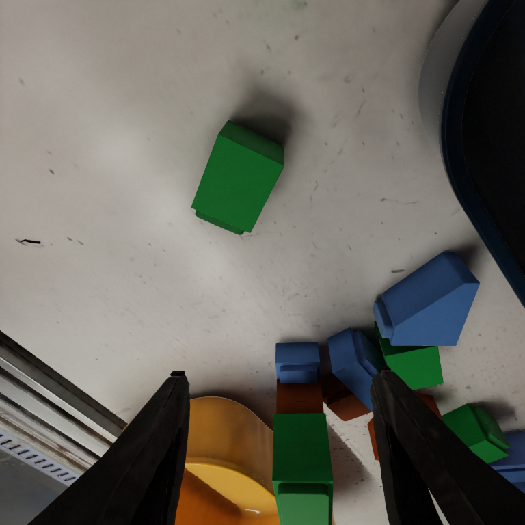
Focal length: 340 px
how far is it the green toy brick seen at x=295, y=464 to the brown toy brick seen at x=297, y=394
approximately 57 mm

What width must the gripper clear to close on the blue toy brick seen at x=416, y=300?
approximately 59 mm

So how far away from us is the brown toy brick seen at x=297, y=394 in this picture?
approximately 235 mm

